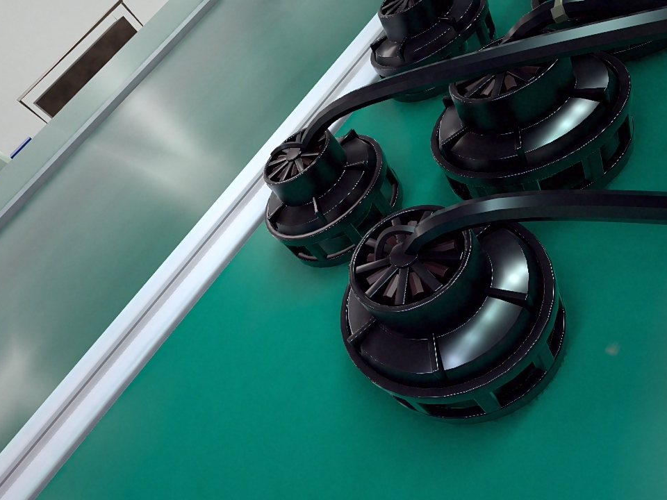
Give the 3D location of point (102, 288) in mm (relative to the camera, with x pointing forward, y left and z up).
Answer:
(202, 117, -19)

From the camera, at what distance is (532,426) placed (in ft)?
0.23

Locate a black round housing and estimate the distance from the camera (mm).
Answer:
[462,340], 66 mm

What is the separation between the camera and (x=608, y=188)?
0.09 meters

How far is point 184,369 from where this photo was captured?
12.5 centimetres

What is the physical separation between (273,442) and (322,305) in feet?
0.11

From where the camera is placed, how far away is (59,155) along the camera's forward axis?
1.616ft

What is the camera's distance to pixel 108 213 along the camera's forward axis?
26.9 cm

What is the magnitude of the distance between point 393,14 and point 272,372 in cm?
11.0

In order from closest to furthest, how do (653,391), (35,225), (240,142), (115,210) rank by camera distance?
1. (653,391)
2. (240,142)
3. (115,210)
4. (35,225)

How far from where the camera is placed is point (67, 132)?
1.861 ft

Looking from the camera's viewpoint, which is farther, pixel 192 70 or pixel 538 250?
pixel 192 70

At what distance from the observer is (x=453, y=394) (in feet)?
0.21

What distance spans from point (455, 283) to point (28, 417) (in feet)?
0.62

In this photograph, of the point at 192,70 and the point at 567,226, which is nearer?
the point at 567,226

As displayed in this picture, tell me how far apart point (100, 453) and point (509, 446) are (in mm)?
116

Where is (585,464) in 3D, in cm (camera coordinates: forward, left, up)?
(6.4, -3.6, -3.1)

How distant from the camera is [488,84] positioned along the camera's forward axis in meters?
0.09
